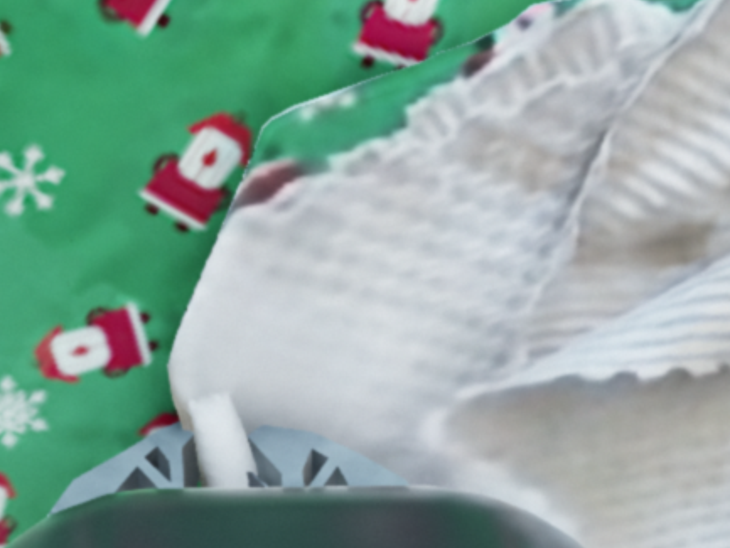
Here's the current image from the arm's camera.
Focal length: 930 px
more distant of the spot at column 290, row 442 / the spot at column 680, row 419 - The spot at column 680, row 419.
the beige ribbed garment at column 678, row 300 distance from viewpoint - 19.6cm.
the spot at column 617, row 275 range from camera - 18.9cm.
the spot at column 316, row 307 z-depth - 16.9cm.
